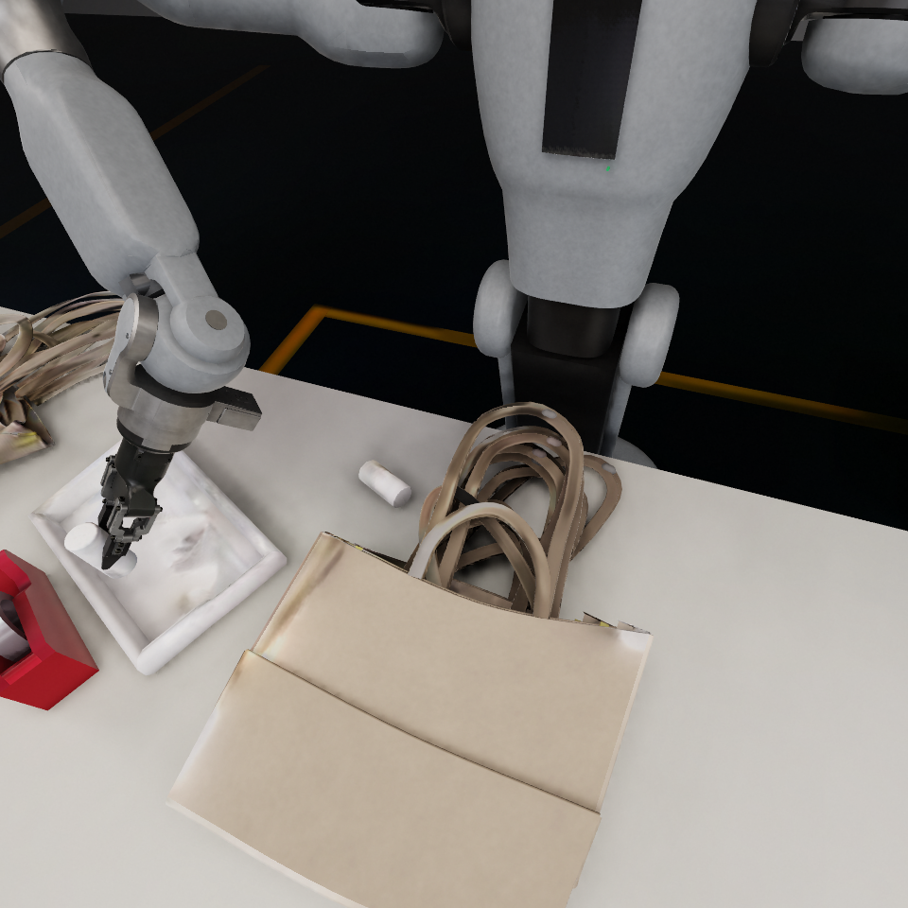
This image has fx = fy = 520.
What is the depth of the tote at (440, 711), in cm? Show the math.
True span ~ 49.3 cm
Edge pixels: (338, 904), (582, 443)
Apparent span = sqrt((582 - 338)**2 + (904 - 443)**2) = 522 px
Depth = focal length * true span / apparent span = 520 * 49.3 / 522 = 49.1 cm
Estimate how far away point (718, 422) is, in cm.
176.8
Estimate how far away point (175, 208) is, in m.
0.46
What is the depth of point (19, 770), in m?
0.56
